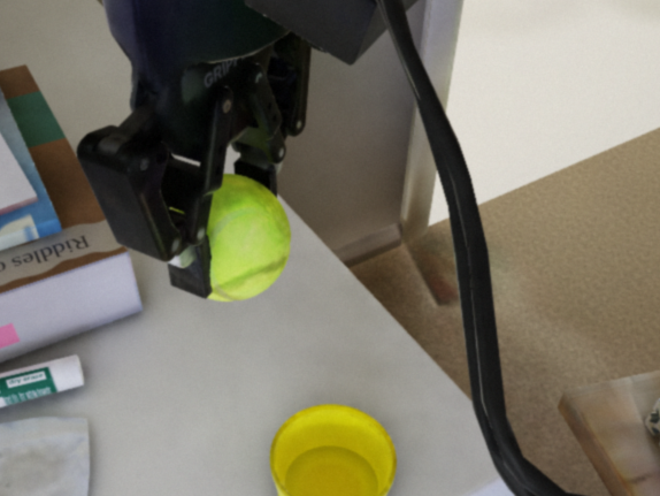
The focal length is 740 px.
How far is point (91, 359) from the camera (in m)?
0.433
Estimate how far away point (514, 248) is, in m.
2.043
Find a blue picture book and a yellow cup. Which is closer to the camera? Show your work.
Blue picture book: at (40, 215), depth ≈ 42.9 cm
Yellow cup: at (327, 475), depth ≈ 36.9 cm
Comparison: 36.9 < 42.9
Closer to the camera: yellow cup
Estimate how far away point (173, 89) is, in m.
0.279
